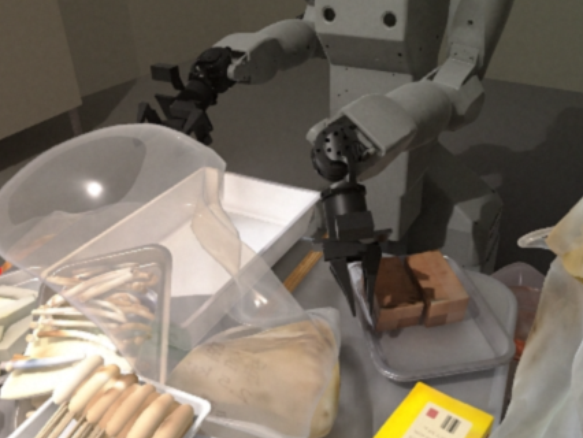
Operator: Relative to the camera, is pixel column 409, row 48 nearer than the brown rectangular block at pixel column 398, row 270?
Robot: No.
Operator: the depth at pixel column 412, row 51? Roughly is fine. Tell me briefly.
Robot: 105 centimeters.
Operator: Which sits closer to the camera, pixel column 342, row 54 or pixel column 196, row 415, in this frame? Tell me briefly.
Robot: Pixel column 196, row 415.
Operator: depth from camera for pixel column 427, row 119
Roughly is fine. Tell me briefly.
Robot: Approximately 90 centimeters.
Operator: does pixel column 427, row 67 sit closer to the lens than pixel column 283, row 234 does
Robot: No.
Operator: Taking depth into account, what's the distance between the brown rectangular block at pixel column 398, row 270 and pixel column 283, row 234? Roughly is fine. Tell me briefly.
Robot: It's about 19 centimeters.
